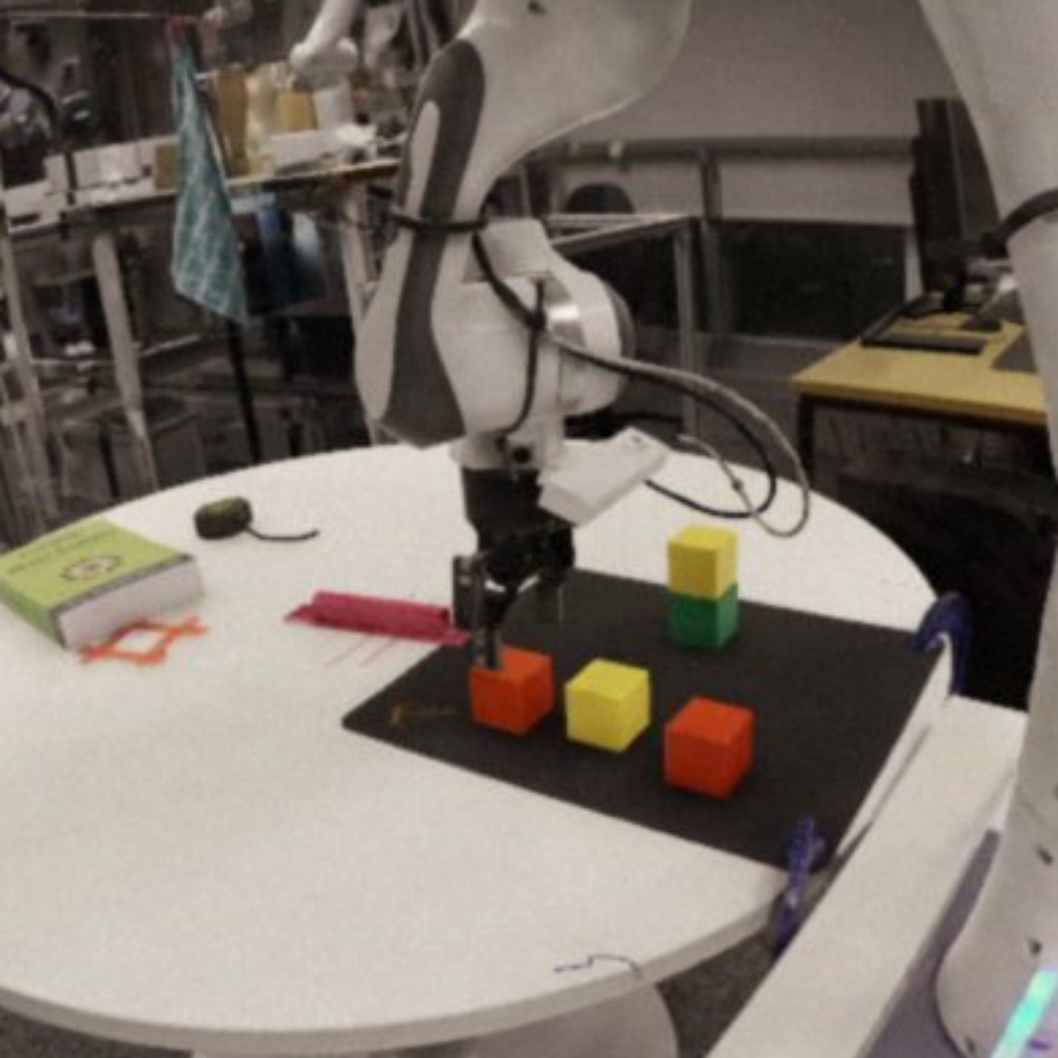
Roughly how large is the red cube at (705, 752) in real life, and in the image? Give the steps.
Real size ≈ 6.7 cm
Edge pixels: (697, 791), (717, 703)
Apparent size = sqrt((717 - 697)^2 + (791 - 703)^2) = 90 px
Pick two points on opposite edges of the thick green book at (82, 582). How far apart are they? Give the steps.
Real size ≈ 19.9 cm
Edge pixels: (14, 611), (168, 548)
Apparent size = sqrt((168 - 14)^2 + (611 - 548)^2) = 166 px
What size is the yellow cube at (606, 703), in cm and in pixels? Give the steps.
Real size ≈ 6.9 cm
Edge pixels: (606, 662), (606, 748)
Apparent size = 748 - 662 = 86 px
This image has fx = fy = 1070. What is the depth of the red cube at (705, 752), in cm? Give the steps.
Distance from the camera = focal length * real size / apparent size = 1070 * 6.7 / 90 = 79.7 cm
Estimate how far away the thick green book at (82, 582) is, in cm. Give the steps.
Distance from the camera = focal length * real size / apparent size = 1070 * 19.9 / 166 = 128.3 cm
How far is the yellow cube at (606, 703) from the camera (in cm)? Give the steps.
Distance from the camera = focal length * real size / apparent size = 1070 * 6.9 / 86 = 85.8 cm
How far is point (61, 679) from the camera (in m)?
1.055
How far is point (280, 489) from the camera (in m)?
1.535
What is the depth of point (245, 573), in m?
1.254
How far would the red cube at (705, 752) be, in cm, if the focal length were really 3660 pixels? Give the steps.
Distance from the camera = focal length * real size / apparent size = 3660 * 6.7 / 90 = 272.5 cm
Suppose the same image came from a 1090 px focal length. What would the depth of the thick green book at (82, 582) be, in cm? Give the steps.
Distance from the camera = focal length * real size / apparent size = 1090 * 19.9 / 166 = 130.7 cm
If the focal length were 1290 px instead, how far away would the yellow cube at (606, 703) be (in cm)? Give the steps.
Distance from the camera = focal length * real size / apparent size = 1290 * 6.9 / 86 = 103.5 cm
